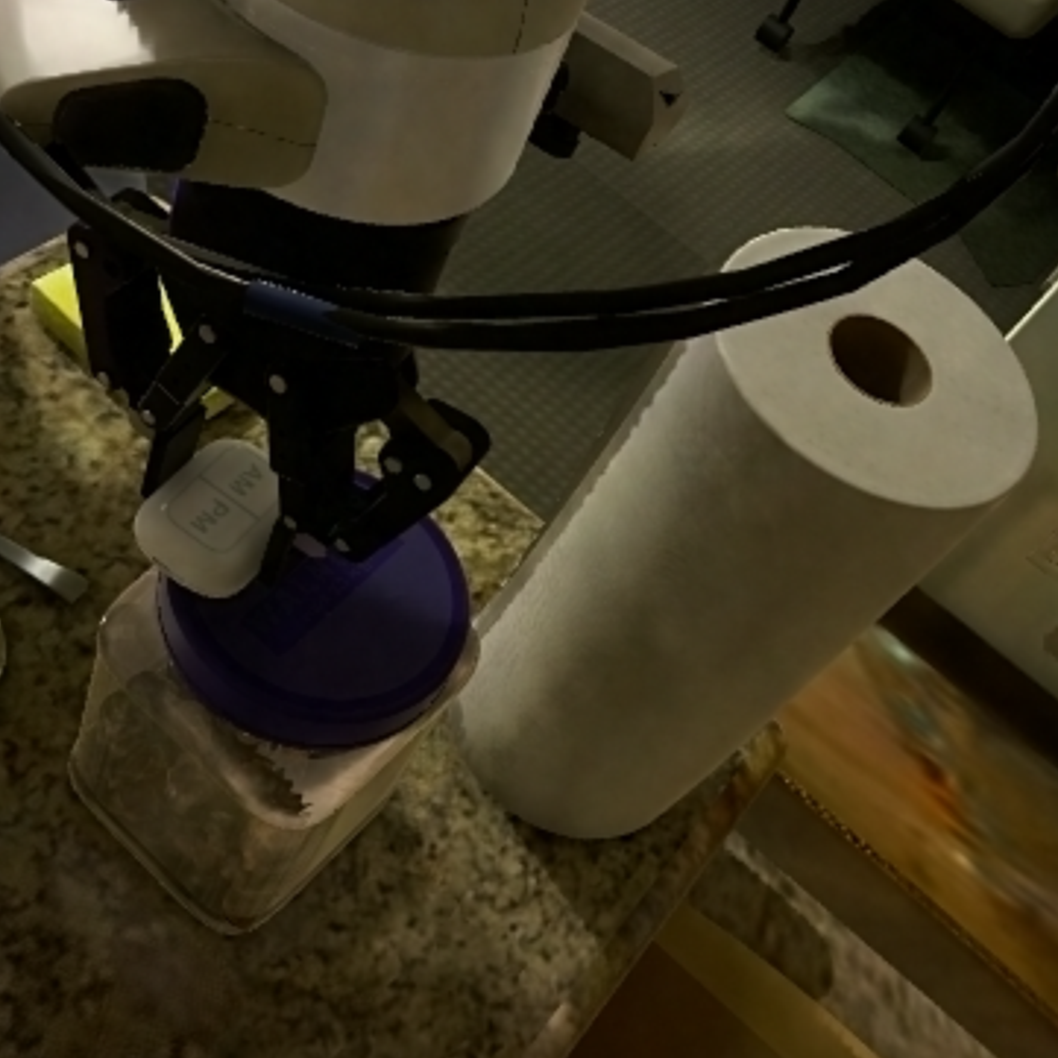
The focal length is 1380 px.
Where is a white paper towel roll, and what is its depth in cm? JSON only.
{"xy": [707, 572], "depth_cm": 50.3}
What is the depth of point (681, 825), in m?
0.69
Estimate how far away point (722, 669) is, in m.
0.54
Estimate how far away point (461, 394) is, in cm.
218.2
